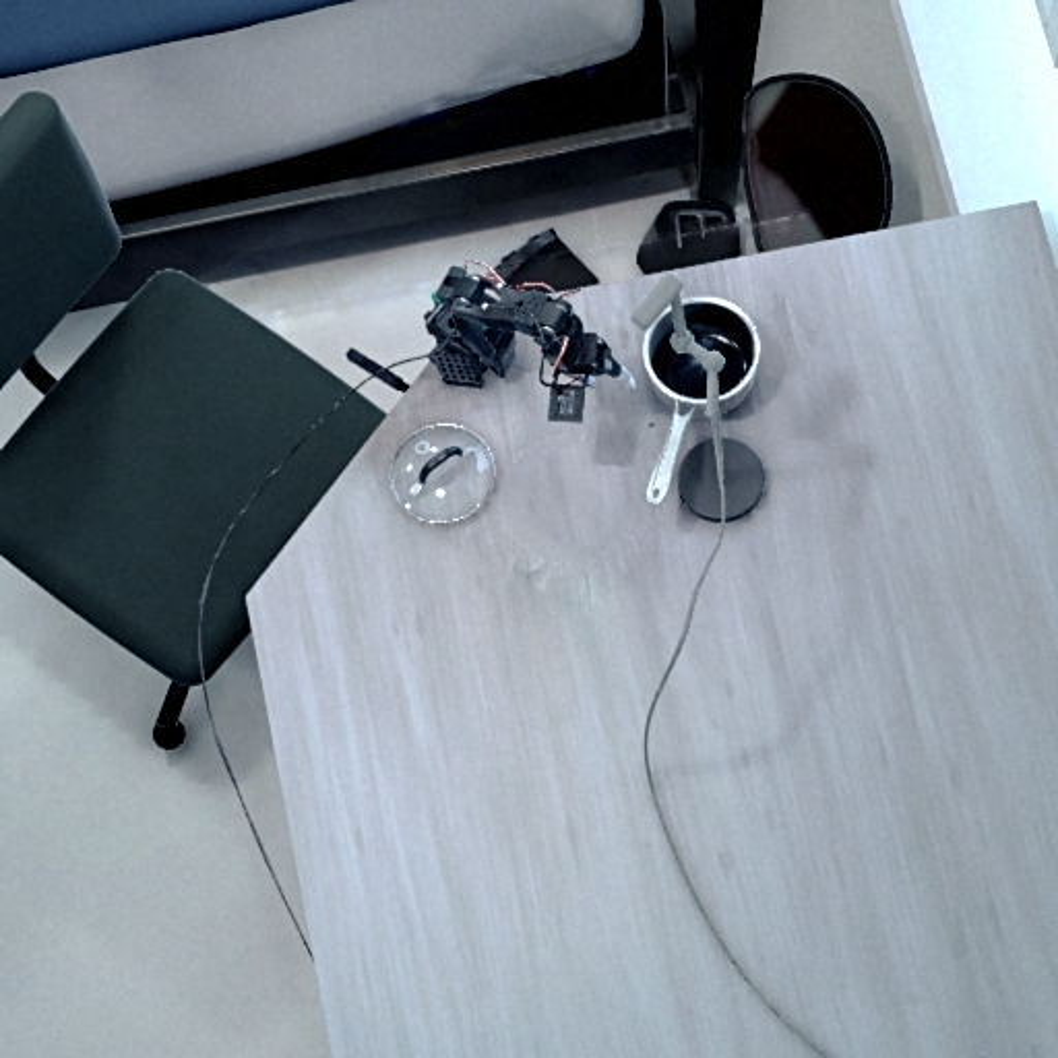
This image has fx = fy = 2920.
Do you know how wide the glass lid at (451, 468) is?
It's about 0.14 m across.
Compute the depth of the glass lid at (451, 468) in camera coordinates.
The glass lid at (451, 468) sits about 3.96 m away.
